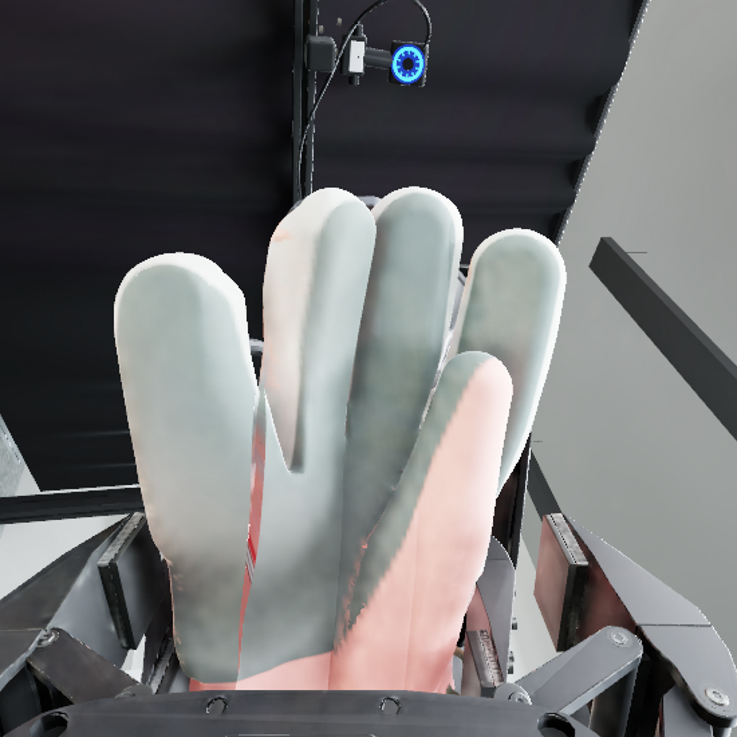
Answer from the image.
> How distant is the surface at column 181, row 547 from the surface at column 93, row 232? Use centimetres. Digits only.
125.7
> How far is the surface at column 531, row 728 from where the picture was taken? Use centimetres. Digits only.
6.6
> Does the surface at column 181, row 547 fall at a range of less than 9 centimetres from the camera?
No.
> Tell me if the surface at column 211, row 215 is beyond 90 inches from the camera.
No.
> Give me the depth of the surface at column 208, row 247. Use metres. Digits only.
1.257
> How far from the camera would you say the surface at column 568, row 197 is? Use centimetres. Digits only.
131.5
